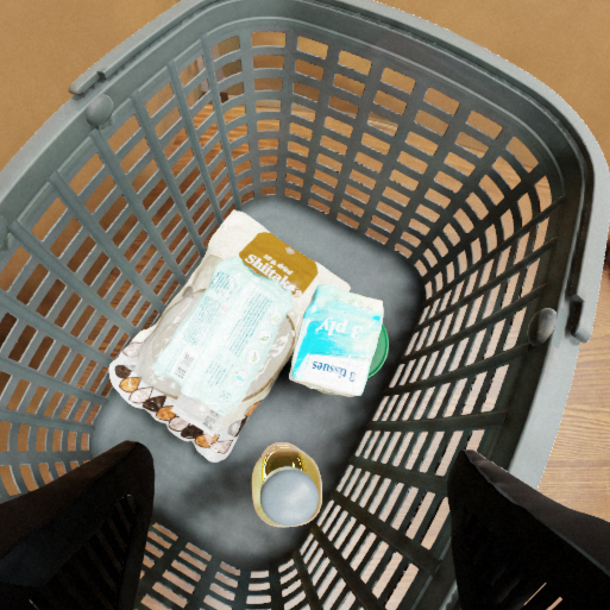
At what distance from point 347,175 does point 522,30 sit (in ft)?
0.960

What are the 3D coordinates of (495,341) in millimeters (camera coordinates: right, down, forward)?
(230, 43, 440)

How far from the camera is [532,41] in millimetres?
344

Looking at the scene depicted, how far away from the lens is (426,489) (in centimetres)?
18.8

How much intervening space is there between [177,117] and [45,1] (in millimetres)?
307

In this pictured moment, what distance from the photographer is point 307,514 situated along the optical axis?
0.197 m

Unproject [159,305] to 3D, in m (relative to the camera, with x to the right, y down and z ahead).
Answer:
(-0.139, -0.001, 0.362)

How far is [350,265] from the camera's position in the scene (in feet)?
1.399

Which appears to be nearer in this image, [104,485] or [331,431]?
[104,485]

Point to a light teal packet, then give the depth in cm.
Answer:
[228,324], 33.8 cm

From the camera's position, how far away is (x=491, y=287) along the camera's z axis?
0.841 ft

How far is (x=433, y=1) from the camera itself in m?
0.336

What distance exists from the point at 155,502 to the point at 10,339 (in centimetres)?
21.6

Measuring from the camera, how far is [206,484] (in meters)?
0.339

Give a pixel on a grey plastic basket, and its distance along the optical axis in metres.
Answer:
[197, 503], 0.332 metres

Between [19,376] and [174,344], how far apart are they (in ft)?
0.453

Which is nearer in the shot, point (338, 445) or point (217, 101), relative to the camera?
point (217, 101)

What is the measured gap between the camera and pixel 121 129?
0.363 m

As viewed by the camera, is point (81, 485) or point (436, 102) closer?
point (81, 485)
